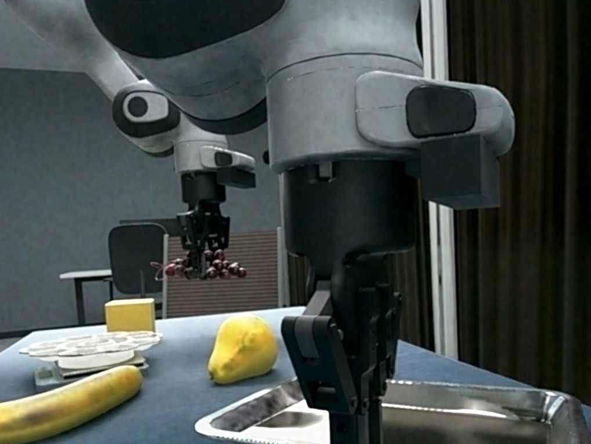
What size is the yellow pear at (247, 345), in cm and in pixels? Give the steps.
Real size ≈ 7.4 cm
Edges: (211, 355), (274, 338)
Apparent size = √((274 - 211)² + (355 - 338)²) = 65 px
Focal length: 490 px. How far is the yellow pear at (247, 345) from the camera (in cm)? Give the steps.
Distance from the camera = focal length × real size / apparent size = 490 × 7.4 / 65 = 55.8 cm
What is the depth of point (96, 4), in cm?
24.4
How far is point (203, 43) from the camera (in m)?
0.244
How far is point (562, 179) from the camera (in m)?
0.610
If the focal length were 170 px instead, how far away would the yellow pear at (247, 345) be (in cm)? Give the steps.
Distance from the camera = focal length × real size / apparent size = 170 × 7.4 / 65 = 19.4 cm
